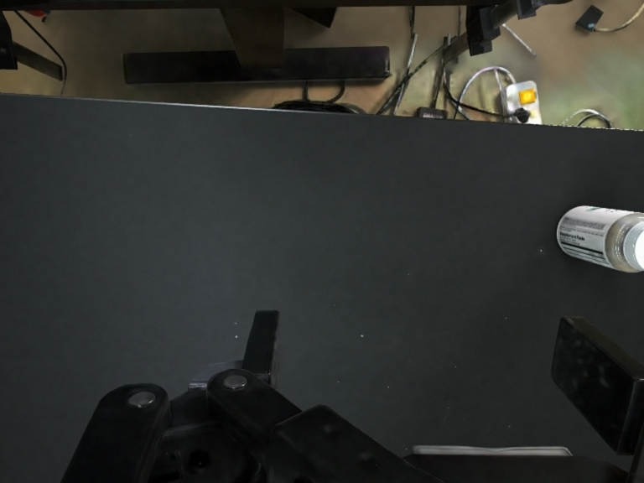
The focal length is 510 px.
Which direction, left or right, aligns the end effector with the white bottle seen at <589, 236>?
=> right
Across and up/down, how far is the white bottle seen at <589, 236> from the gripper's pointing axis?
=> 20.8 cm right and 4.7 cm down
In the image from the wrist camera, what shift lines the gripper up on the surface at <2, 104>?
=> 29.6 cm left and 6.2 cm up
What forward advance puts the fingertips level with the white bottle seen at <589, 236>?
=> 26.4 cm
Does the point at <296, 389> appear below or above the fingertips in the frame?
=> below
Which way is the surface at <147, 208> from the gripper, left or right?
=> left
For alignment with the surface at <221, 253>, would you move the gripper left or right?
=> left
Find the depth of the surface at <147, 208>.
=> 46.6 cm
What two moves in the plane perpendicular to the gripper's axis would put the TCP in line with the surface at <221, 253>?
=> 11.4 cm left and 7.2 cm down
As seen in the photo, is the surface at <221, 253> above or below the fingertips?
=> above
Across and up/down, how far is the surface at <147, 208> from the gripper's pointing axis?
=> 17.9 cm left and 2.9 cm down
